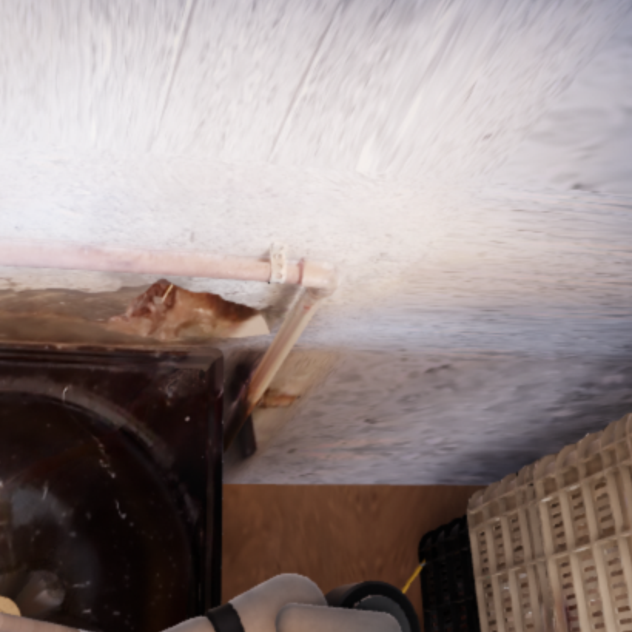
farther-by the pinkish wall pipe near (x=231, y=264) vs the spot at (x=606, y=39)	30 centimeters
farther-by the spot at (x=472, y=268) vs the spot at (x=111, y=104)	32 centimeters
farther-by the spot at (x=142, y=393) vs the spot at (x=170, y=56)	54 centimeters
shallower of the spot at (x=100, y=284) and the spot at (x=273, y=523)	The spot at (x=100, y=284)
the pinkish wall pipe near (x=231, y=264) distance from the spot at (x=170, y=56)	33 centimeters
the spot at (x=142, y=393) distance from the spot at (x=111, y=104)	55 centimeters
